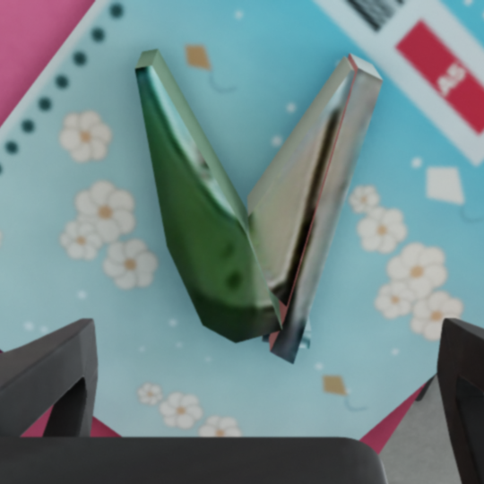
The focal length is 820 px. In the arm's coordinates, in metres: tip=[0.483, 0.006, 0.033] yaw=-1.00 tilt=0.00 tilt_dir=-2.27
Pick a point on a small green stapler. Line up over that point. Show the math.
Small green stapler: pixel (220, 254)
Where the gripper would land: (260, 240)
Offset right in the picture: about -0.012 m
Offset up in the picture: about -0.003 m
Picture right, in the arm's axes = (cos(yaw), sin(yaw)) = (cos(-1.00), sin(-1.00)) = (0.540, -0.841)
Picture up, in the arm's axes = (-sin(yaw), cos(yaw)) = (0.841, 0.540)
Move = offset right * picture right + offset up * picture up = -0.012 * (0.540, -0.841) + (-0.003) * (0.841, 0.540) = (-0.009, 0.008) m
Target = tip + move = (0.483, 0.006) + (-0.009, 0.008) = (0.474, 0.014) m
Distance to move = sqrt((-0.009)^2 + 0.008^2) = 0.012 m
Lined up already (within 0.02 m)? 0.012 < 0.02, so yes
